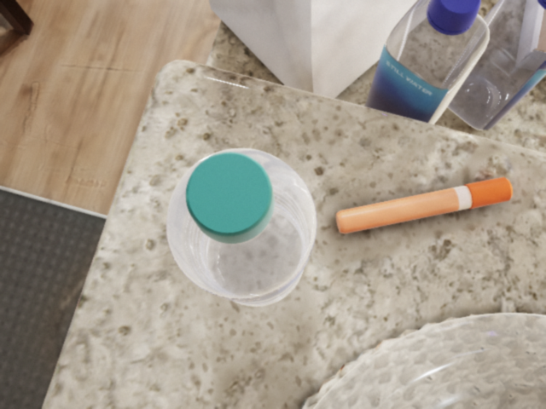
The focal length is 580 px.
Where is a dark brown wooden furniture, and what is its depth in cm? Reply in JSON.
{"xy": [19, 22], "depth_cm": 143.7}
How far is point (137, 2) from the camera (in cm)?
151.6
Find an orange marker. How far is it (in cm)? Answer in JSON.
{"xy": [445, 198], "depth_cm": 38.0}
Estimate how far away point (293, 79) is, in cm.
52.2
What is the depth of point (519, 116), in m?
0.533
